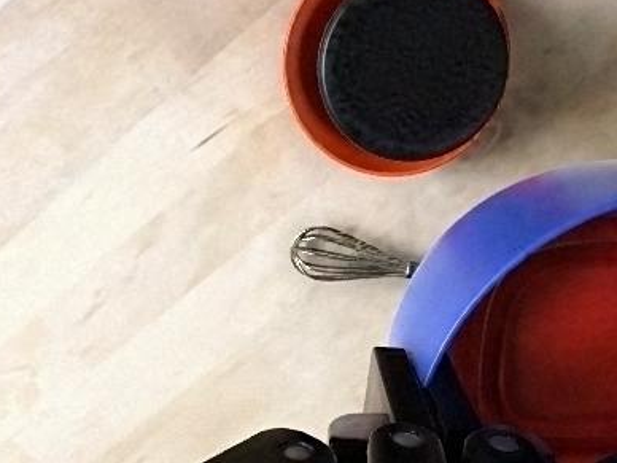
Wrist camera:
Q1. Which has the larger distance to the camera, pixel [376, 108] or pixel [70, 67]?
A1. pixel [70, 67]

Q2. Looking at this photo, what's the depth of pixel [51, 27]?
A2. 30.3 centimeters

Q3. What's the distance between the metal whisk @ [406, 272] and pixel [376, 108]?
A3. 12.5 centimeters

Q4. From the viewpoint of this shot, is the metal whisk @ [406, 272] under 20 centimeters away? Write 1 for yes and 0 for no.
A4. 0

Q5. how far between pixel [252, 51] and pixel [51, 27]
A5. 7.9 centimeters

